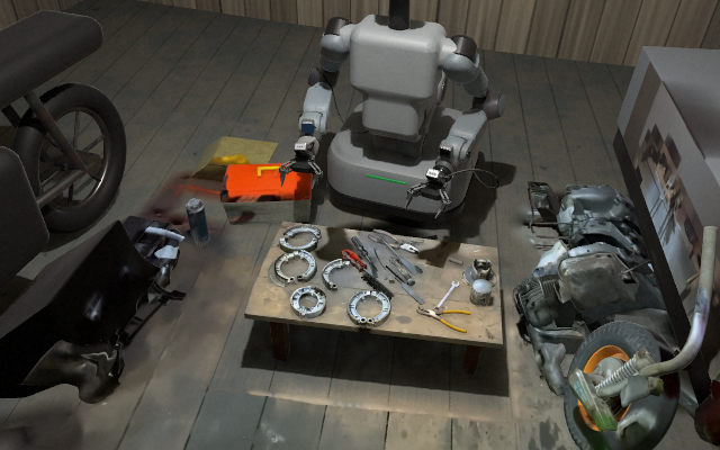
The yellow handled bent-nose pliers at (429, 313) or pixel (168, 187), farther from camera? pixel (168, 187)
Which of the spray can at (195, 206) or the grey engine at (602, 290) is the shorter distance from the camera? the grey engine
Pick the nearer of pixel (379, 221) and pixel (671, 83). pixel (671, 83)
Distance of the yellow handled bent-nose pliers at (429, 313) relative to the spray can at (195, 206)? about 98 cm
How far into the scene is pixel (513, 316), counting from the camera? about 210 cm
